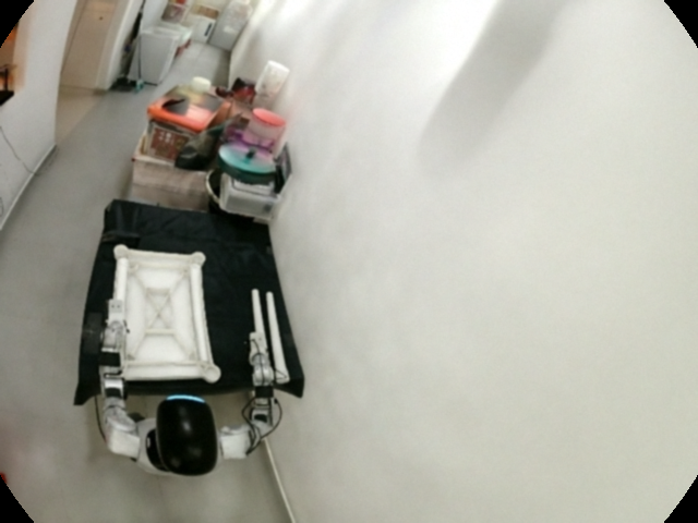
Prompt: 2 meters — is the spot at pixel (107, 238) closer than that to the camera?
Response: yes

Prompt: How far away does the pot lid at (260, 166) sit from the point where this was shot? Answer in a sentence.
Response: In camera coordinates, the pot lid at (260, 166) has a depth of 1.351 meters.

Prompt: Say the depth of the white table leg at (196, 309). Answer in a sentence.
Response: The range from the camera to the white table leg at (196, 309) is 0.989 meters.

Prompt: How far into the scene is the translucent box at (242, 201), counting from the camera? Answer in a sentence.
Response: Looking through the camera, the translucent box at (242, 201) is about 1.296 meters away.

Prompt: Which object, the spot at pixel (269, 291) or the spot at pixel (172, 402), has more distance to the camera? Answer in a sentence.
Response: In terms of distance to the camera, between the spot at pixel (269, 291) and the spot at pixel (172, 402) the larger belongs to the spot at pixel (269, 291).

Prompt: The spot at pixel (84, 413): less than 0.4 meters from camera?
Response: no

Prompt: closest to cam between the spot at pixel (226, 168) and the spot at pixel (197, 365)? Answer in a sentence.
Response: Comparing how far the spot at pixel (226, 168) and the spot at pixel (197, 365) are from the camera, the nearer is the spot at pixel (197, 365).

